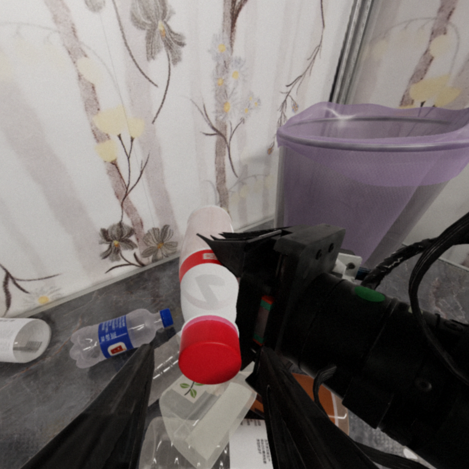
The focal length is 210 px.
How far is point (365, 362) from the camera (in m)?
0.084
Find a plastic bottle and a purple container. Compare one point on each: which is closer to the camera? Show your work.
Plastic bottle: at (136, 329), depth: about 32.4 cm
Purple container: at (375, 136), depth: about 38.8 cm
Compare the depths: 32.4 < 38.8
Closer to the camera: plastic bottle
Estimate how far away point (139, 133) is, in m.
0.414
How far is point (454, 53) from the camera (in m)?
0.413
